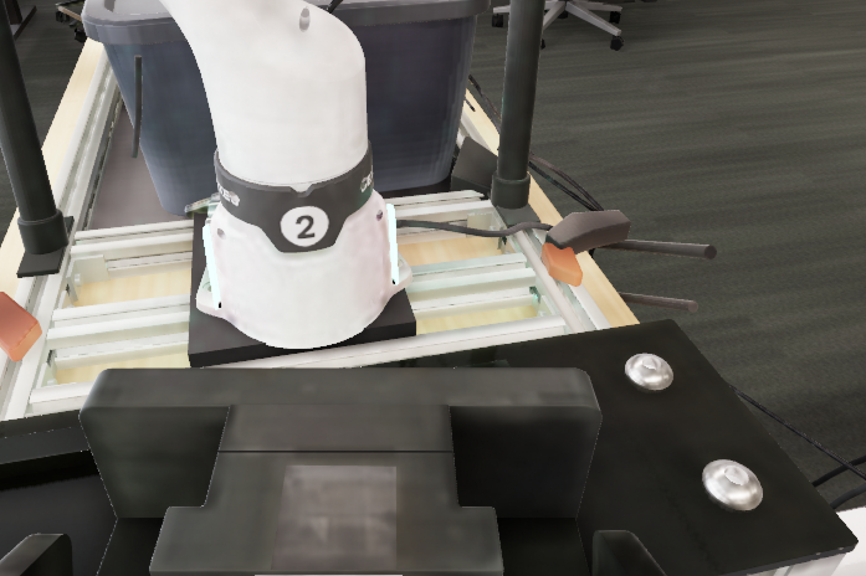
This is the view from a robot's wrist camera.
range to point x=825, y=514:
16.3 centimetres
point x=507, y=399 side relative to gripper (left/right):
right
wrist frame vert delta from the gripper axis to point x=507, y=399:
up 2.7 centimetres
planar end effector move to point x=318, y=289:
left 4.4 centimetres, then up 0.8 centimetres
